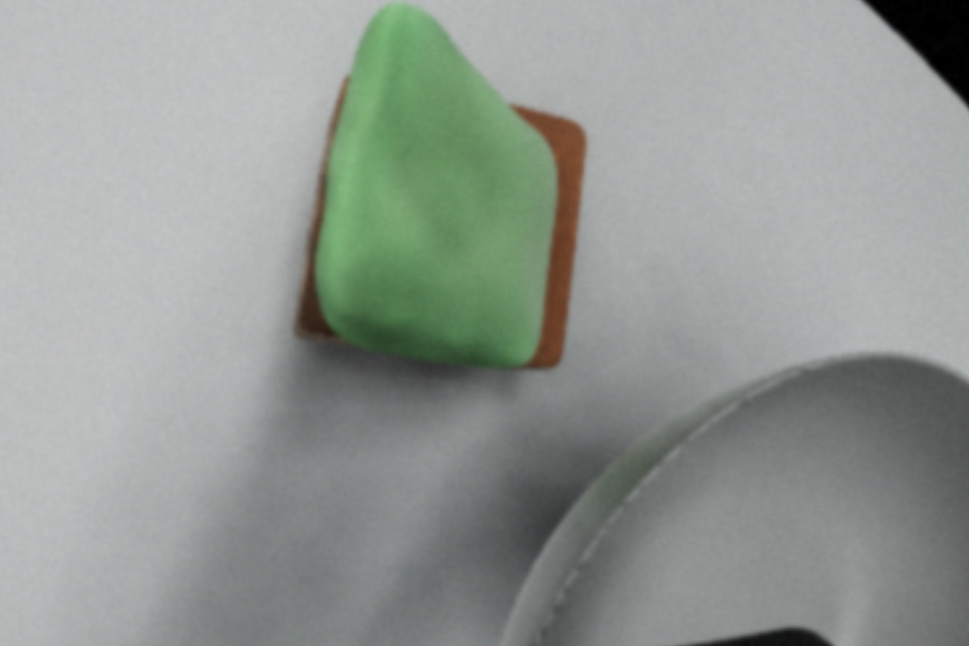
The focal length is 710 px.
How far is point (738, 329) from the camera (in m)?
0.31
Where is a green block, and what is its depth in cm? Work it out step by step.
Pixel: (446, 212)
Edges: (419, 359), (461, 50)
Size in the image = √((461 - 419)² + (359 - 50)²) = 312 px
Actual size ≈ 8.0 cm
Distance = focal length × actual size / size in the image = 710 × 8.0 / 312 = 18.2 cm
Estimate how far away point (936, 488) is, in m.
0.18
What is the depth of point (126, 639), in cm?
21.5
